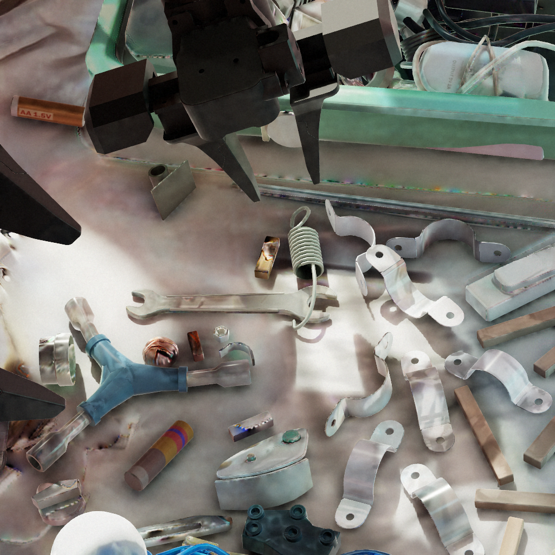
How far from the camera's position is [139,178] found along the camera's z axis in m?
1.187

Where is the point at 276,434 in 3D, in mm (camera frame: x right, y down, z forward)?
(-1, 92, 1054)

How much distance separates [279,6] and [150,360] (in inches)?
10.63

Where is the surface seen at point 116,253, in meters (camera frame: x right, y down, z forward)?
(-0.102, -0.015, 1.147)

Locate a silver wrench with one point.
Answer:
[252, 301]

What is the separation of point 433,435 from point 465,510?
0.054 m

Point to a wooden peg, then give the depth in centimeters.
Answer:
[537, 456], 100.6 centimeters

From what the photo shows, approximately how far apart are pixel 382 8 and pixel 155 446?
0.282 m

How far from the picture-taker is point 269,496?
101.1 centimetres

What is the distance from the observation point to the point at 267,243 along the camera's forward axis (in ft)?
3.733

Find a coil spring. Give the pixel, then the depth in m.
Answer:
[303, 244], 1.121 m

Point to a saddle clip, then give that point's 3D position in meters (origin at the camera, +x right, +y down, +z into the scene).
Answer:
(396,275), at (0.073, -0.002, 1.105)

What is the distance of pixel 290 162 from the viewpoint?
1.192 m

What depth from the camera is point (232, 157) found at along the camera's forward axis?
3.515 ft

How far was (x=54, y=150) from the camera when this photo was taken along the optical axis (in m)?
1.202

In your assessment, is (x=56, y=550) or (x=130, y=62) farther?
(x=130, y=62)

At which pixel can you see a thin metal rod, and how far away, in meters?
(441, 211), 1.147 meters

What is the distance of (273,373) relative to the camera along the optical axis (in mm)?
1082

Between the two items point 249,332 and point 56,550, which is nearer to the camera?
point 56,550

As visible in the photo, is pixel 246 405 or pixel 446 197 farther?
pixel 446 197

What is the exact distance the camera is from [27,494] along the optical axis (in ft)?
3.399

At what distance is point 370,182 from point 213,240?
0.112 meters
